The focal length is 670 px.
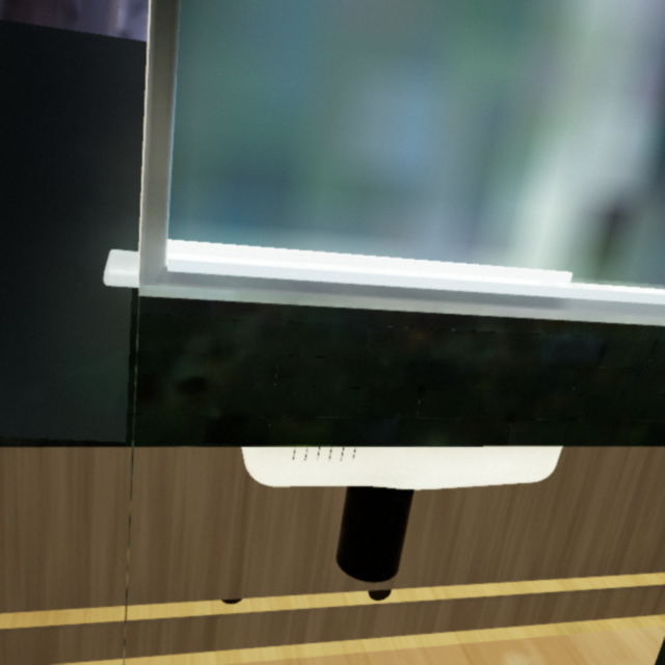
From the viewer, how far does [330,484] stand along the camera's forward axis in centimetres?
129.0

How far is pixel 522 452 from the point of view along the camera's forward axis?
1356 mm

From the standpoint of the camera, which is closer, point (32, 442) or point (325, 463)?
point (32, 442)

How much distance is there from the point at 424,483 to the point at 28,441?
0.742m

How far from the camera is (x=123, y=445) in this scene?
0.945 meters

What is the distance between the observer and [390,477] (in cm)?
130.2

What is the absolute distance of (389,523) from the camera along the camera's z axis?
4.783ft

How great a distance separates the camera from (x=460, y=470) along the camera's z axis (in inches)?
52.60

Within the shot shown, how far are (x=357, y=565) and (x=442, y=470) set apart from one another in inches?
13.51

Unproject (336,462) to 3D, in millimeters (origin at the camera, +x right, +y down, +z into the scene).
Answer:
(7, 244, 1256)

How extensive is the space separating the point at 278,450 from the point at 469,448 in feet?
1.248

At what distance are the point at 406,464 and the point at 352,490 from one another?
21.9 centimetres

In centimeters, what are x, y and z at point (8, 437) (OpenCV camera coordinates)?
(-44.5, 14.5, 92.3)

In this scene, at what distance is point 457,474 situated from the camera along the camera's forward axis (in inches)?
52.67

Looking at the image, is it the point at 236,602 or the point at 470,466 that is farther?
the point at 236,602

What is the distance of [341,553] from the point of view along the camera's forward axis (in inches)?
60.24

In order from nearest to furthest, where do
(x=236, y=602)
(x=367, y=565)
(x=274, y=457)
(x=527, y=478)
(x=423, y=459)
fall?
(x=274, y=457) → (x=423, y=459) → (x=527, y=478) → (x=367, y=565) → (x=236, y=602)

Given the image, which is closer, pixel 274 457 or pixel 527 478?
pixel 274 457

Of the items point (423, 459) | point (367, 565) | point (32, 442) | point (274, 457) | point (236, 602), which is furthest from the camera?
point (236, 602)

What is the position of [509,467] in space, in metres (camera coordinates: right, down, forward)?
(0.360, 0.273, 1.363)

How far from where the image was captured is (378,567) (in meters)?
1.494

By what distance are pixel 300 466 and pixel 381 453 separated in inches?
6.17

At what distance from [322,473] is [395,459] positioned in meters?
0.143
